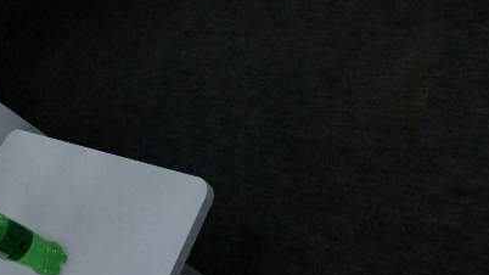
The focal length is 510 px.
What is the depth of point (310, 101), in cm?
183.0
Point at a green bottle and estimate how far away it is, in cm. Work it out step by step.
Pixel: (27, 245)
Edge pixels: (4, 257), (21, 224)
Size in pixels = sqrt((21 - 4)**2 + (257 - 224)**2) = 37 px
Real size ~ 6.2 cm
Distance from the camera = focal length * real size / size in pixels = 510 * 6.2 / 37 = 85.5 cm
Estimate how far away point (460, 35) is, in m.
1.651
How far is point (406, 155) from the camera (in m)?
1.521
